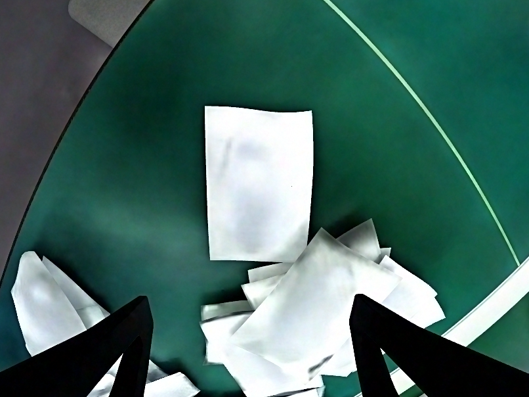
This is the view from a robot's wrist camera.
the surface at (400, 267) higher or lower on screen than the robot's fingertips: Higher.
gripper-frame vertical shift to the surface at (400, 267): 2.4 centimeters down.
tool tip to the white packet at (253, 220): 6.9 centimeters.
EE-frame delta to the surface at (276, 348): 1.4 centimeters to the right, 6.5 centimeters down and 3.9 centimeters forward.
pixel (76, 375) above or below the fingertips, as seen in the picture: Below.
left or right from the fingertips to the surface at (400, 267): Right.
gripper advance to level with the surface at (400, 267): 5.6 centimeters.
